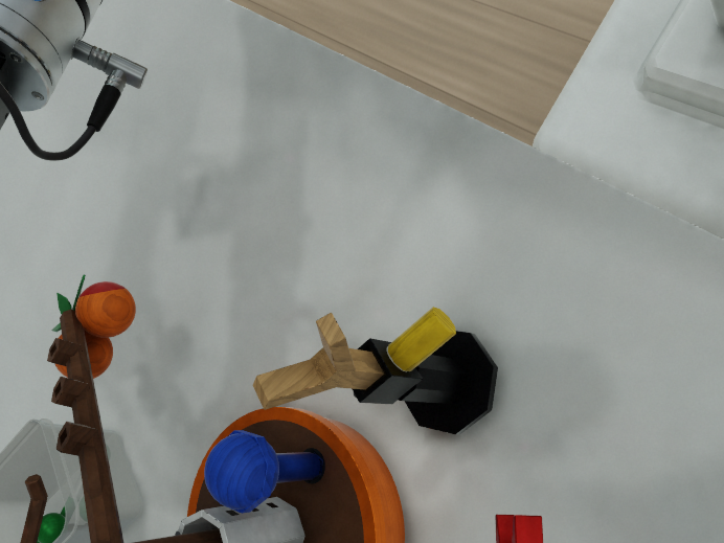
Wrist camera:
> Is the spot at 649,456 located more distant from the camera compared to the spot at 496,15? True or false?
False
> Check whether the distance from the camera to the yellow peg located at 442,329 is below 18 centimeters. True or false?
False
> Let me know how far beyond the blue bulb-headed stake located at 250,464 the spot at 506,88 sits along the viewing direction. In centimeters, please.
91.7
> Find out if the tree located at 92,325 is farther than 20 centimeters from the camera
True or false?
True
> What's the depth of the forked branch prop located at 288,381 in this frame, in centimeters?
26.3
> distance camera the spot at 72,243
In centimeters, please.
58.0
